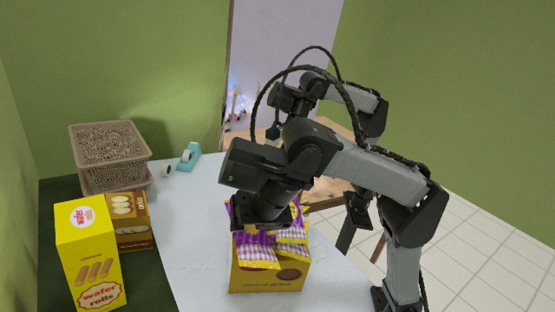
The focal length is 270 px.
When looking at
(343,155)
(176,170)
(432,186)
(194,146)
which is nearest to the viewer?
(343,155)

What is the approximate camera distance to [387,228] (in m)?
0.523

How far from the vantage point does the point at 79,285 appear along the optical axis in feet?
1.741

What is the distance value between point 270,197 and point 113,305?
48.6 cm

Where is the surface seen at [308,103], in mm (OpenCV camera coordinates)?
(88, -150, 771)

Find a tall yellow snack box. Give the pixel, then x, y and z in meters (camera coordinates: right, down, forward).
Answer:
(89,220), at (-0.366, 0.126, 0.525)

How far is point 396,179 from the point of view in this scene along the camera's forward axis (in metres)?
0.418

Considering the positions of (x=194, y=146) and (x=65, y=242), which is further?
(x=194, y=146)

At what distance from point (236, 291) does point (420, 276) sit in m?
0.433

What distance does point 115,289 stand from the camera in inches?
23.07

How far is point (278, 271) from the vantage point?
26.29 inches

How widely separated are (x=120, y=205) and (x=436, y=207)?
0.720m

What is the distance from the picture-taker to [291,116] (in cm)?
78.9

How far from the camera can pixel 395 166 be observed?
16.49 inches

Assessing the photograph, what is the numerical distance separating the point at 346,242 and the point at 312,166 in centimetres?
90.2

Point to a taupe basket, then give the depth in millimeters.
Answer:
(117, 150), 815 millimeters

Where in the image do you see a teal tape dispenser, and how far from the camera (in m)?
(195,155), 1.166 m

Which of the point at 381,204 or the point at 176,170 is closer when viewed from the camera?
the point at 381,204

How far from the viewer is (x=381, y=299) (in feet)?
2.407

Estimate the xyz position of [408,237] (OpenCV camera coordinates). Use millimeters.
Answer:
(220, 137, 454)
